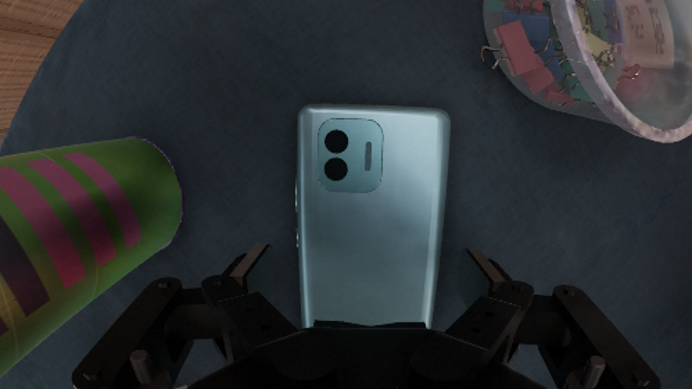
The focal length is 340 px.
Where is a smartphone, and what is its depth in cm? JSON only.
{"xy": [383, 189], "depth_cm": 16.3}
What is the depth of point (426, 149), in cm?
16.0
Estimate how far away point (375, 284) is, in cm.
17.3
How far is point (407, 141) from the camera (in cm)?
15.9
